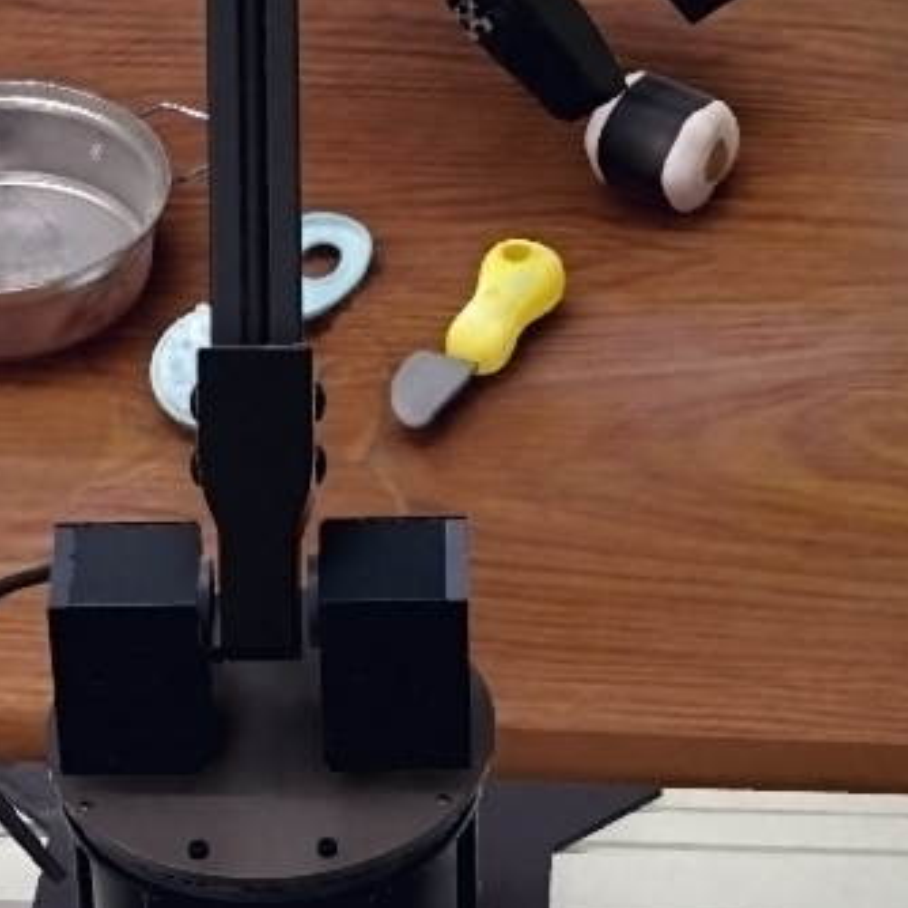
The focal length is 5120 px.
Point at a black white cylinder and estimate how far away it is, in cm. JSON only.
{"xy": [694, 148], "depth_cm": 146.5}
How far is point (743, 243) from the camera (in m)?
1.470
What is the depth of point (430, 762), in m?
1.132
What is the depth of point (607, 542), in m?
1.369
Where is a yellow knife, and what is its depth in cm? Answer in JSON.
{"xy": [520, 267], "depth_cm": 143.2}
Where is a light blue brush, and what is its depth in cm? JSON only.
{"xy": [330, 294], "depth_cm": 145.0}
